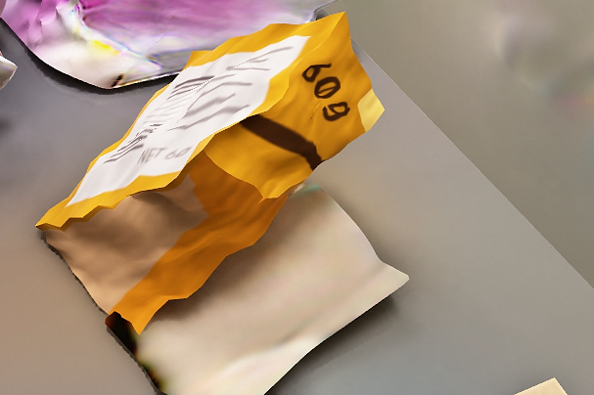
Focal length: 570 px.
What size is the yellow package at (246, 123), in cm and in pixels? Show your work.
Actual span ≈ 13.4 cm
Edges: (83, 284), (348, 24)
Span in pixels = √((348 - 83)² + (284 - 24)²) = 371 px
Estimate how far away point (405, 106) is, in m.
0.317
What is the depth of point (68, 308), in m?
0.197
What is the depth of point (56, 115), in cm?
27.0
